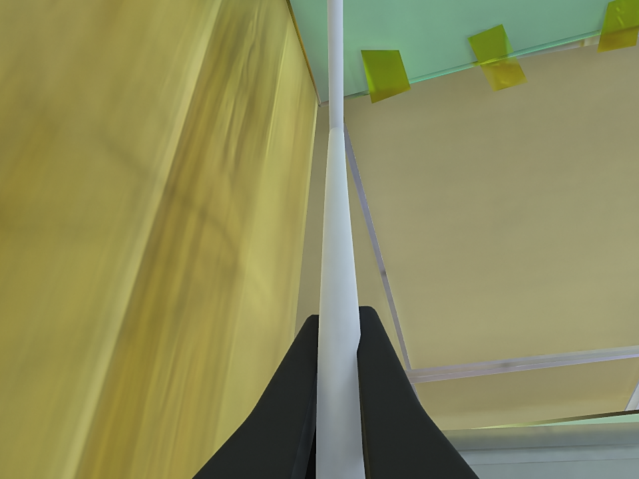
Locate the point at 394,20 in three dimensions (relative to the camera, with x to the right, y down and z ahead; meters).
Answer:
(0.099, -0.291, 0.768)

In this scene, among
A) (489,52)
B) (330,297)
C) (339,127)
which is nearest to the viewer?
(330,297)

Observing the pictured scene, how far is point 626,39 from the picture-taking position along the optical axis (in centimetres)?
80.8

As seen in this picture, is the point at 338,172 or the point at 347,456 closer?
the point at 347,456

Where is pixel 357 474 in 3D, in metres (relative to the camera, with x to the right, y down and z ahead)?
(0.005, 0.032, 0.080)

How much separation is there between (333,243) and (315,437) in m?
0.039

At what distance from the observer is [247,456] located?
0.071m

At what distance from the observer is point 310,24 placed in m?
0.764

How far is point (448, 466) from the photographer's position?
0.064 m

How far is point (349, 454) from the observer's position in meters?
0.080

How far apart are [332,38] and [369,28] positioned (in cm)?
57.6

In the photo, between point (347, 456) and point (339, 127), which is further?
point (339, 127)

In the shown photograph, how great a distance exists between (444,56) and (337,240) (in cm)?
76.1

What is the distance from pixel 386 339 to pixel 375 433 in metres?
0.025

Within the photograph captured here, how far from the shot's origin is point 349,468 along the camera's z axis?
8.0 centimetres

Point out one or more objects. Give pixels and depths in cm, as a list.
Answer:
- white plastic clothes hanger [335, 374]: 8.7 cm

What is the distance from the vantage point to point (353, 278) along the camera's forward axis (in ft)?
0.358

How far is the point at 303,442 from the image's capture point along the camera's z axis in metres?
0.077
